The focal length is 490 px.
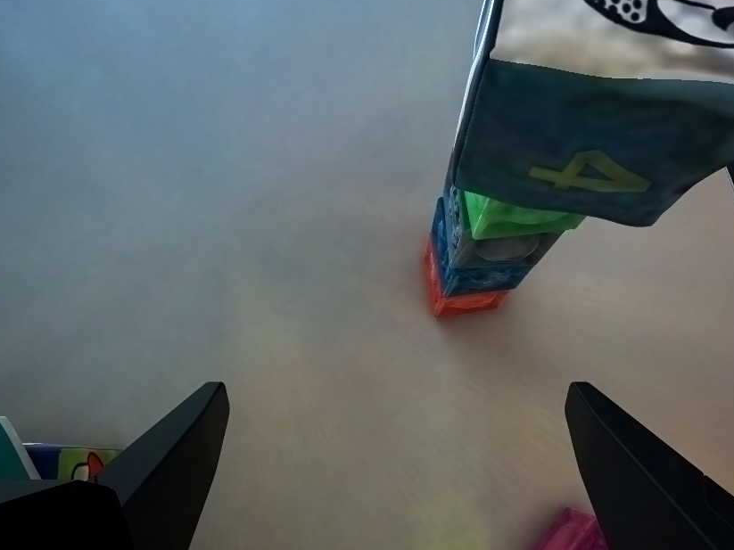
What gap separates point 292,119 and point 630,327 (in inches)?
14.03

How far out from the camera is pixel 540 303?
40.1 centimetres

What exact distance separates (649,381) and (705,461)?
0.067 metres

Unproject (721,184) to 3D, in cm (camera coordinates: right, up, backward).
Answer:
(32.4, 8.3, -42.9)

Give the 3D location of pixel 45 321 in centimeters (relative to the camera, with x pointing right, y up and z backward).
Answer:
(-26.6, -3.8, -41.8)

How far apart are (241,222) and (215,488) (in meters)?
0.218

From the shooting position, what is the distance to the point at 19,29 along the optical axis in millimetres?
527

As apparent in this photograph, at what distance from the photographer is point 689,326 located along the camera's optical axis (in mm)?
388

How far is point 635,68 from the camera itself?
0.119m

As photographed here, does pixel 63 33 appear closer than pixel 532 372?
No

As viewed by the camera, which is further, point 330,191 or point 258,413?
point 330,191

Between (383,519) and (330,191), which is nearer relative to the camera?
(383,519)

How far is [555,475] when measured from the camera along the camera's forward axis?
357 millimetres

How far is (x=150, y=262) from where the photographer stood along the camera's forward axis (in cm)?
43.1

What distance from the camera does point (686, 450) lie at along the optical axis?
35.8 centimetres

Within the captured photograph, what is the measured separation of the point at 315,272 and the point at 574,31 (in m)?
0.319

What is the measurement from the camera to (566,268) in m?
0.410
